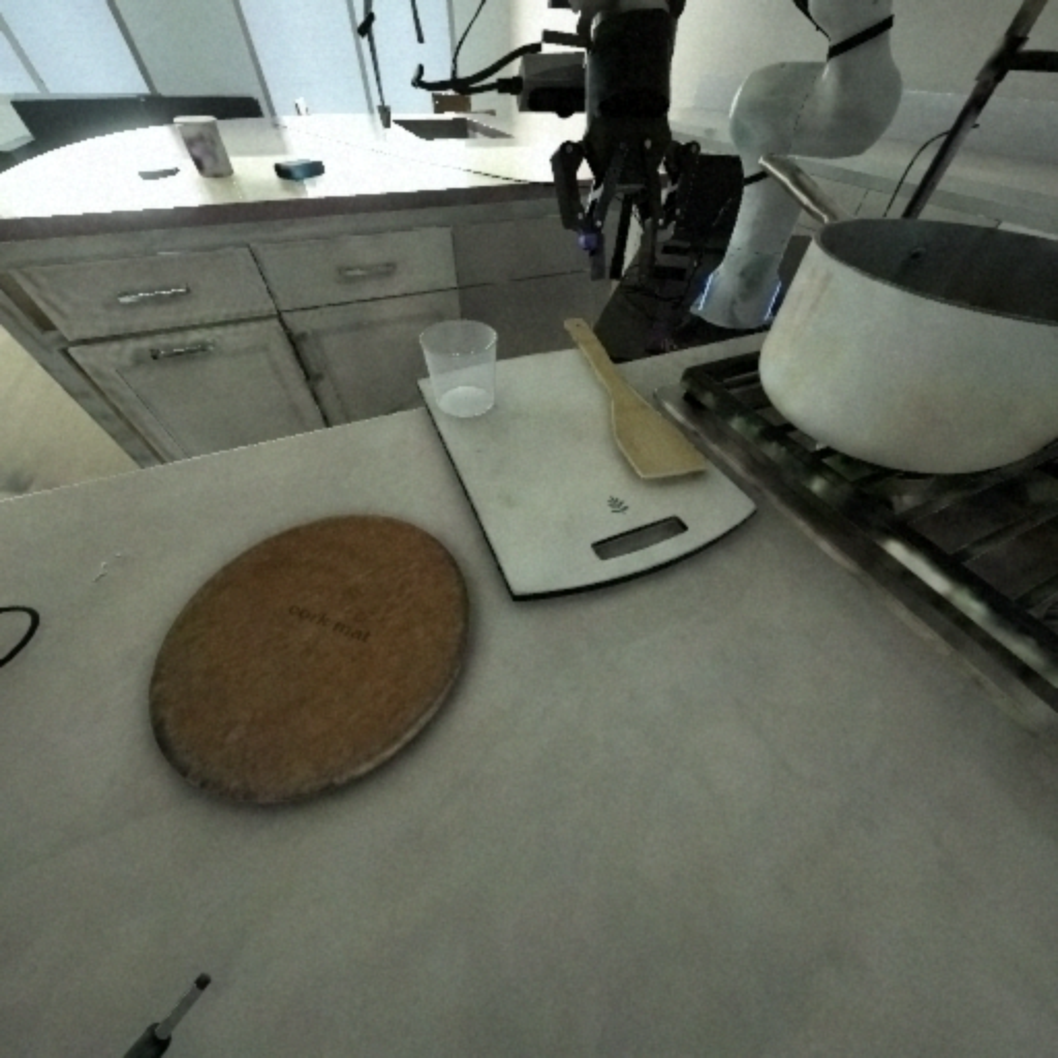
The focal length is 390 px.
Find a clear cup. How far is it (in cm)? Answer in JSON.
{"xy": [449, 364], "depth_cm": 33.9}
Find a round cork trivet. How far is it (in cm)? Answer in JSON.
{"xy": [317, 713], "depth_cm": 21.3}
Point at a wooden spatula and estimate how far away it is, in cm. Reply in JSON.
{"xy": [662, 457], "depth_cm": 34.1}
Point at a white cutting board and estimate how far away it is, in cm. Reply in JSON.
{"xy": [505, 465], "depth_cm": 34.3}
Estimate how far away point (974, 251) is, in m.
0.31
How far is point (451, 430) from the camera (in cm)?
37.2
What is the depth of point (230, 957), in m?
0.16
